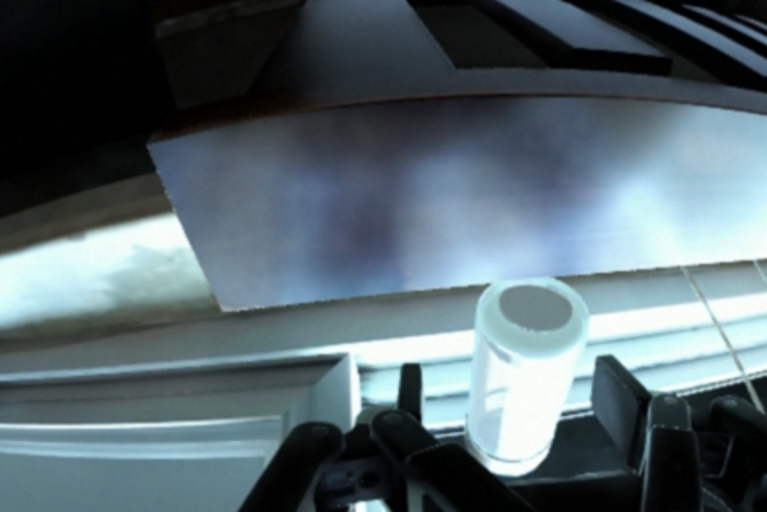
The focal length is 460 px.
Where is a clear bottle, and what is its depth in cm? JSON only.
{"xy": [534, 376], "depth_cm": 15.4}
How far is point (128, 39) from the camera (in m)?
0.257
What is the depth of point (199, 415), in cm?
19.5
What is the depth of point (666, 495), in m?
0.072
